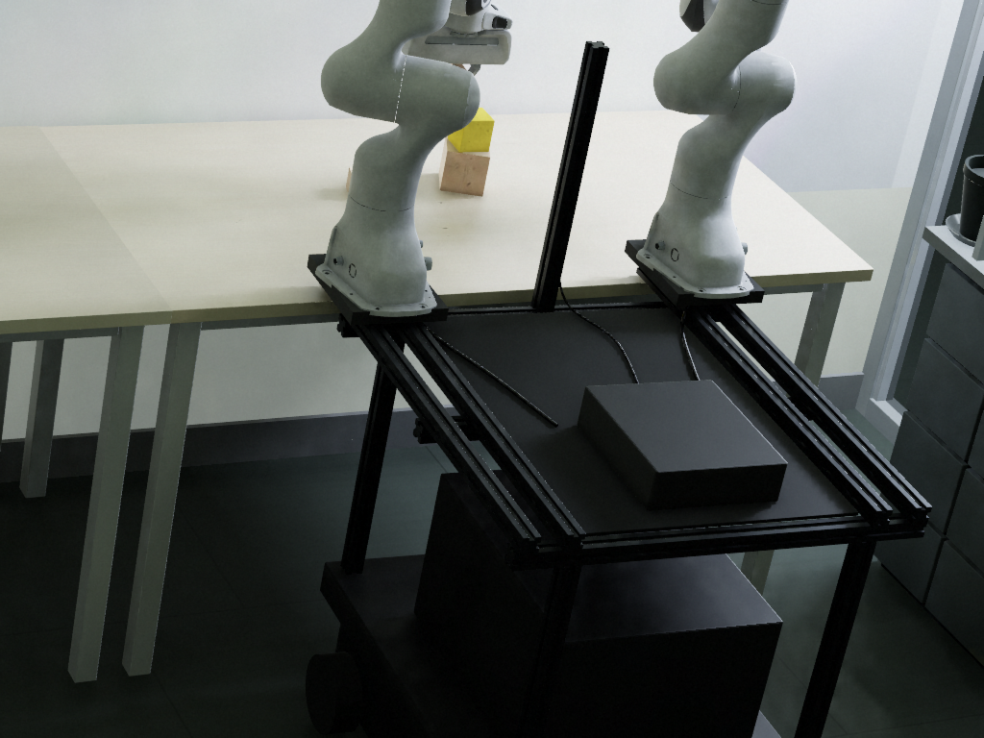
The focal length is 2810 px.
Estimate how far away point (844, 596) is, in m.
4.385
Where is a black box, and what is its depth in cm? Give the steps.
Pixel: (715, 464)
Edges: (596, 449), (767, 440)
Size in pixels = √((767 - 596)² + (449 - 440)²) = 171 px
Physical size ≈ 26.4 cm
Depth = focal length × physical size / size in pixels = 2810 × 26.4 / 171 = 433.8 cm
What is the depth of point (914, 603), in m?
5.629
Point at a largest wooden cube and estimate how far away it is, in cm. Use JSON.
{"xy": [473, 167], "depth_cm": 512.3}
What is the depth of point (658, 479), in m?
4.205
